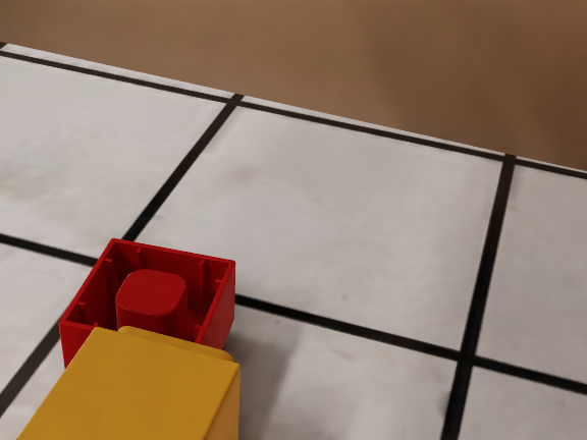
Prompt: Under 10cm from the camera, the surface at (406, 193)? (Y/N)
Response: N.

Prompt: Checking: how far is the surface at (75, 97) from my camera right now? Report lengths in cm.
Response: Around 32.1cm.

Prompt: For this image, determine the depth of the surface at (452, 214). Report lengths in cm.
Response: Around 27.7cm.

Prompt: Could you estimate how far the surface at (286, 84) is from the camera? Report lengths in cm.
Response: Around 42.2cm.

